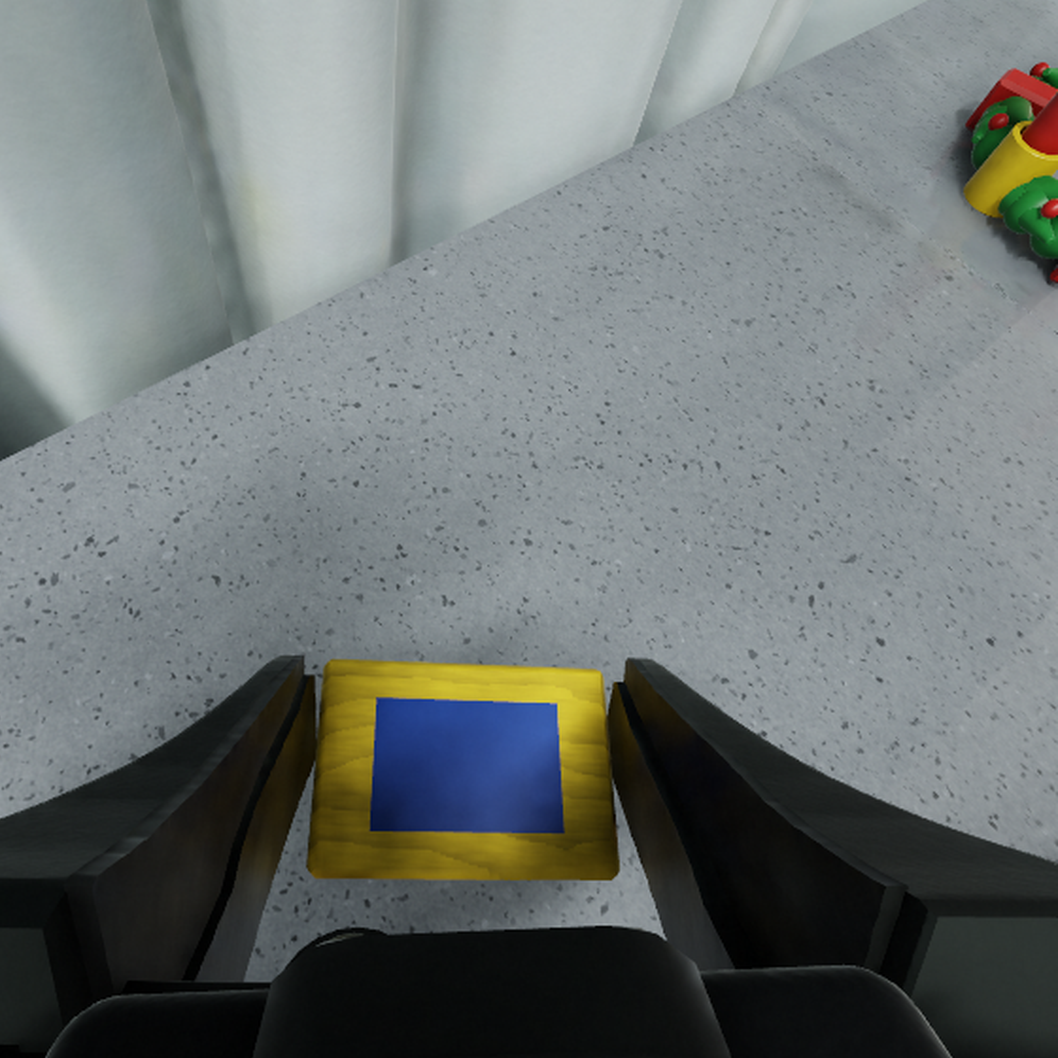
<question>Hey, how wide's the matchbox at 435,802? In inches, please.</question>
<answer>Roughly 1.3 in.</answer>
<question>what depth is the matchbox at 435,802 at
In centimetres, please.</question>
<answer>It's about 10.8 cm away.</answer>
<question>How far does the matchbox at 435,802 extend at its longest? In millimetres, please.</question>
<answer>My estimate is 47 mm.</answer>
